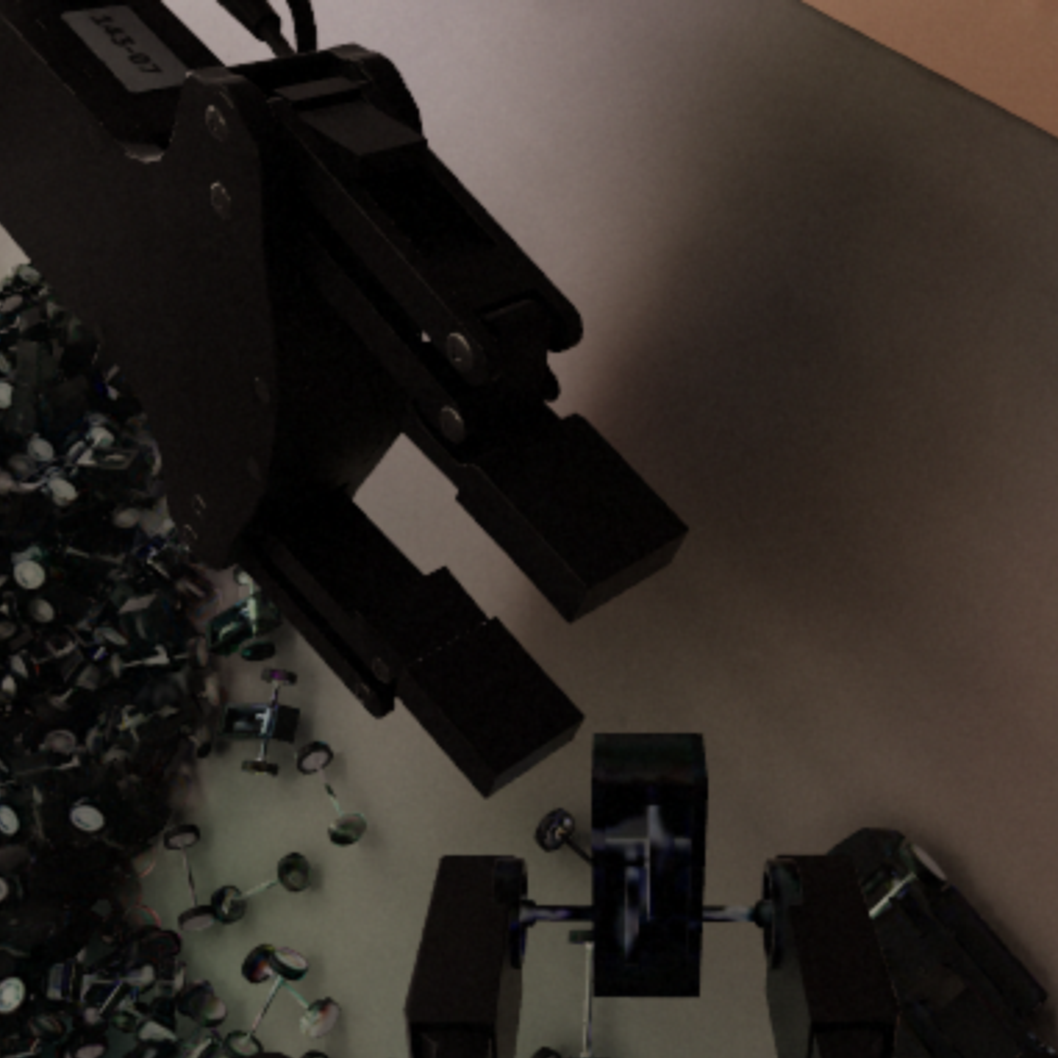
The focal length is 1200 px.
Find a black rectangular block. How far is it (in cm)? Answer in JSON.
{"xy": [662, 767], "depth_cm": 10.3}
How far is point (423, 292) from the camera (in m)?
0.14
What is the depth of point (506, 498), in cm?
13.8
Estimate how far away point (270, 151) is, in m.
0.14
